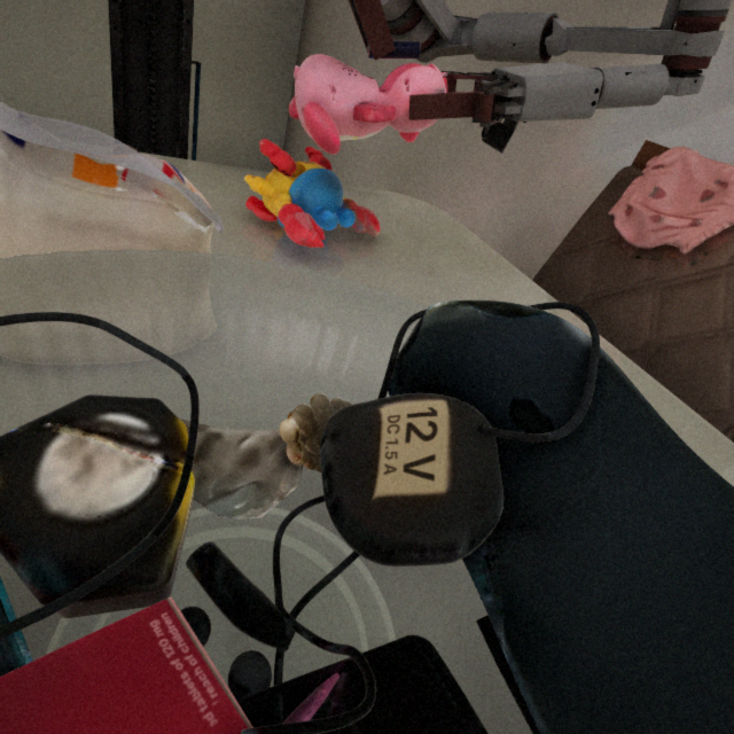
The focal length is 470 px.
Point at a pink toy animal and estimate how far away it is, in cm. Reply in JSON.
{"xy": [356, 102], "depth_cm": 44.4}
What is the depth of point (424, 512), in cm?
20.6
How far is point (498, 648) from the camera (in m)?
0.198
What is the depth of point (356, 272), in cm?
53.3
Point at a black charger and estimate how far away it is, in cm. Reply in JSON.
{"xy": [427, 447], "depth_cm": 22.3}
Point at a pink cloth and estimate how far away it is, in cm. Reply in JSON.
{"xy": [665, 190], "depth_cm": 73.4}
